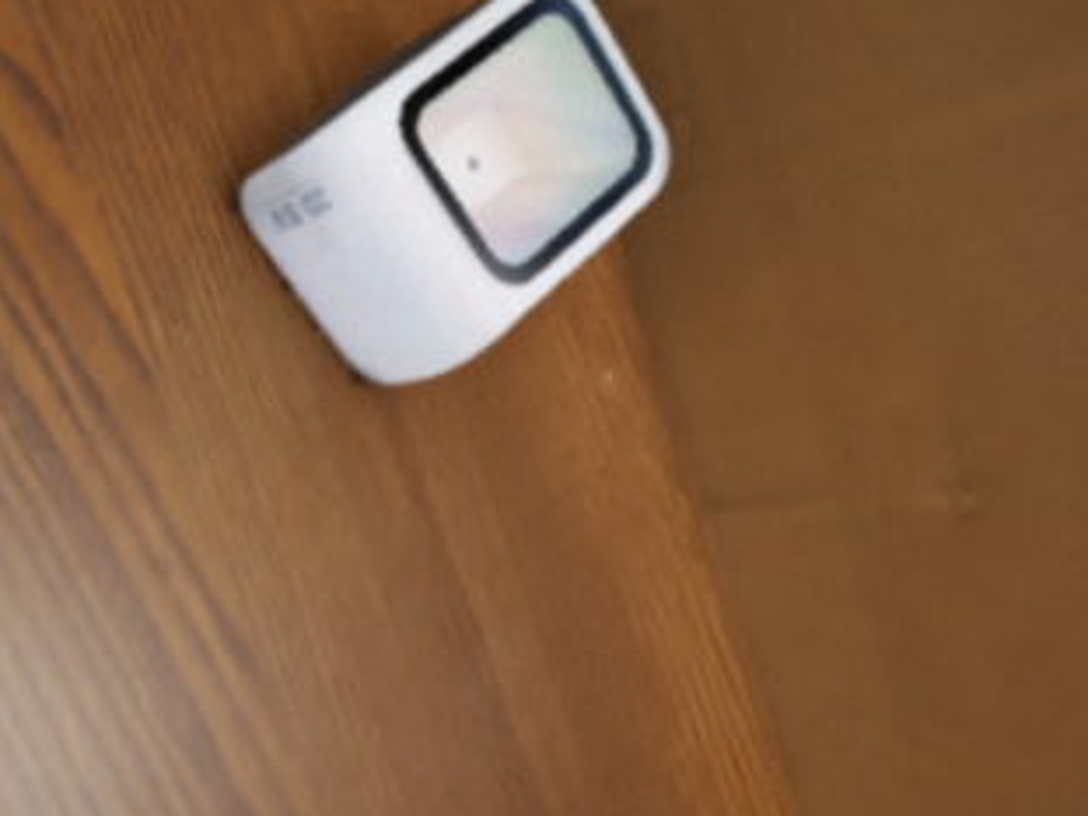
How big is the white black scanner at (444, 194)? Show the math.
True size ≈ 13.9 cm
Edge pixels: (304, 300), (626, 59)
Size in the image = √((626 − 304)² + (300 − 59)²) = 402 px
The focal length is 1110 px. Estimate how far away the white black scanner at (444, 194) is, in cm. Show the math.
Depth = focal length × true size ÷ size in the image = 1110 × 13.9 ÷ 402 = 38.4 cm
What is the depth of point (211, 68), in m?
0.385
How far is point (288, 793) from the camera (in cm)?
36.6
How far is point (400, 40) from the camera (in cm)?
44.5
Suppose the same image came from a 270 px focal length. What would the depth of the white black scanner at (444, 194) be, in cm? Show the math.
Depth = focal length × true size ÷ size in the image = 270 × 13.9 ÷ 402 = 9.3 cm
